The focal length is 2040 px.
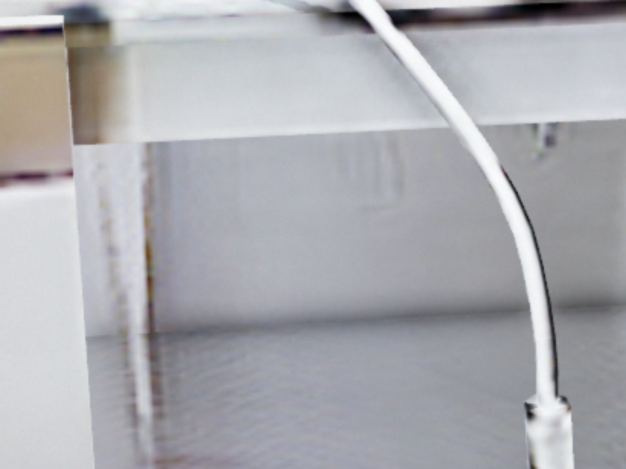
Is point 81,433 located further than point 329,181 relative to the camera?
No

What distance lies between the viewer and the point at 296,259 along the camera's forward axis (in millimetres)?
753

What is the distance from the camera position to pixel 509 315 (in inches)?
30.32

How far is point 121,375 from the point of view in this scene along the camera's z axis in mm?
735

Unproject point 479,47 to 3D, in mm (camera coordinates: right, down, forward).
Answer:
(33, -38, 409)

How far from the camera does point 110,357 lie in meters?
0.746

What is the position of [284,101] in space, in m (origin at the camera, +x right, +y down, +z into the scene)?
(-0.006, -0.027, 0.410)

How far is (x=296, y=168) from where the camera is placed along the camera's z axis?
73.5 centimetres

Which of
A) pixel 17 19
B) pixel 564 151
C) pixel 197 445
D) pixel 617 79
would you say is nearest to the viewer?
pixel 17 19

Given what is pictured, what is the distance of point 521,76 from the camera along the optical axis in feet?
1.355

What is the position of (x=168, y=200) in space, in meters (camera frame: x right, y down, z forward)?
(-0.052, -0.012, 0.736)

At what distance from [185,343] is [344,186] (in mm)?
84

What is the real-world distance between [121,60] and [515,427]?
33.6 centimetres

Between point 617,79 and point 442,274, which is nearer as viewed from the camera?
point 617,79

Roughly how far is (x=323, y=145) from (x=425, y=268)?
6.5cm

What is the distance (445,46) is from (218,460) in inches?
12.09

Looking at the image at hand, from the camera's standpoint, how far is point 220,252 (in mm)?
748

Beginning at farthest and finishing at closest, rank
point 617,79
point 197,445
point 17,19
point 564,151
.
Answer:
point 564,151
point 197,445
point 617,79
point 17,19

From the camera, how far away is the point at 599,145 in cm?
74.3

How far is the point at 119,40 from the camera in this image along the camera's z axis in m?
0.396

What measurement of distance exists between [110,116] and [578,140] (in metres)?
0.360

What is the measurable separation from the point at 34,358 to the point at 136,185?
314 mm

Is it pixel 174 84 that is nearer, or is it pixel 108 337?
pixel 174 84
